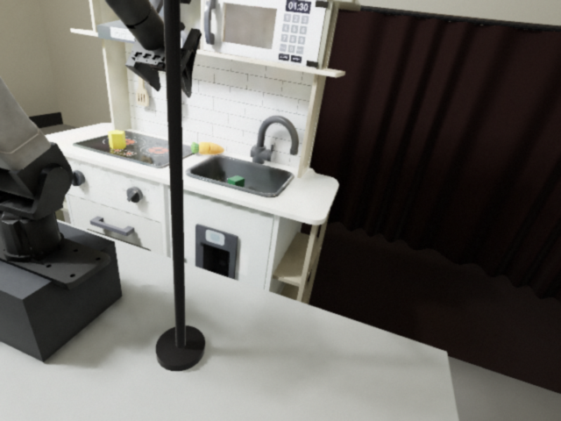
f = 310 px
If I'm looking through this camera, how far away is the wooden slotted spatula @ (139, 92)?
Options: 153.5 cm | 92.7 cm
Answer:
92.7 cm
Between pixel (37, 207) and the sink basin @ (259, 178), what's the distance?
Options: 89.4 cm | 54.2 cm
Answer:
54.2 cm
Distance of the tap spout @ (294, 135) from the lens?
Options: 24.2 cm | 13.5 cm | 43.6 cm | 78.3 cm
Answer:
78.3 cm
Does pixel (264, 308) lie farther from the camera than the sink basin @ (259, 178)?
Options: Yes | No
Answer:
No
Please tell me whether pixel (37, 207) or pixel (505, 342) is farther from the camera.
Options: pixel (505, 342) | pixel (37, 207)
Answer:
pixel (505, 342)
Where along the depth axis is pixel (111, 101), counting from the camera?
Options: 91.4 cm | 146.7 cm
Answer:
91.4 cm
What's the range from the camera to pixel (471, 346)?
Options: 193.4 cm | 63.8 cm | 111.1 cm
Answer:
111.1 cm
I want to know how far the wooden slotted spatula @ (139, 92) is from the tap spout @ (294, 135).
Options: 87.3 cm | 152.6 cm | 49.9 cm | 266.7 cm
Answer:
49.9 cm
